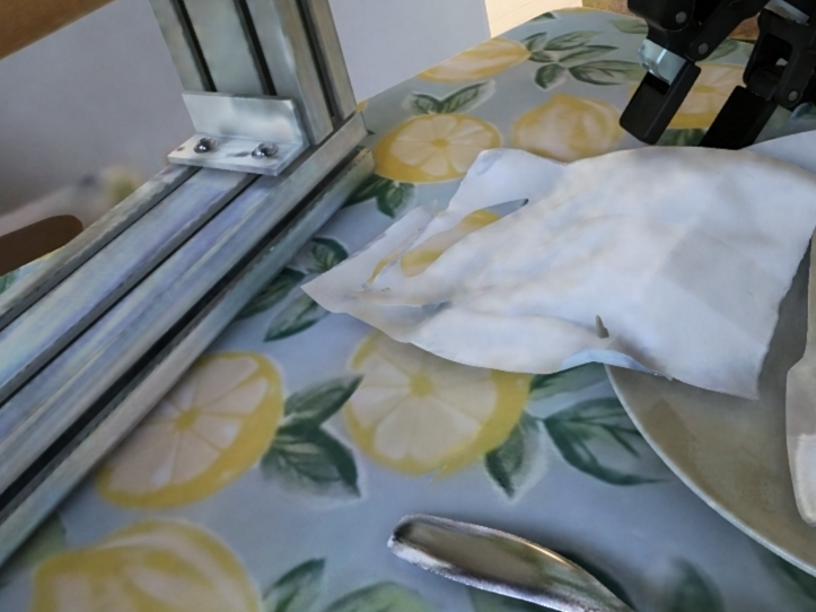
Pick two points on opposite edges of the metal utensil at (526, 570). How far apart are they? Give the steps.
Real size ≈ 7.2 cm
Edges: (393, 530), (619, 598)
Size in pixels = √((619 − 393)² + (598 − 530)²) = 236 px
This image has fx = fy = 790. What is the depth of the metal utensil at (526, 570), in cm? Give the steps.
Distance from the camera = focal length × real size / size in pixels = 790 × 7.2 / 236 = 24.1 cm
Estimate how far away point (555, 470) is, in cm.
25.6
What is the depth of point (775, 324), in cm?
26.3
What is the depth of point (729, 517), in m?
0.200
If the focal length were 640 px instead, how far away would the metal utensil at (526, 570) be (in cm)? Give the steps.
Distance from the camera = focal length × real size / size in pixels = 640 × 7.2 / 236 = 19.5 cm
